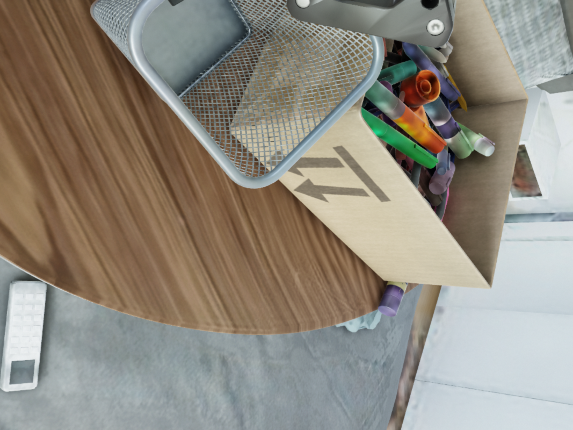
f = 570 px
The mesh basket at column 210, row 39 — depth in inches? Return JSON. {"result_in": 13.3}
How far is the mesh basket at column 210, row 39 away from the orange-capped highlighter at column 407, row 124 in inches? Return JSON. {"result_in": 6.8}
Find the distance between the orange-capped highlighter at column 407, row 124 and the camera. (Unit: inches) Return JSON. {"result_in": 17.1}
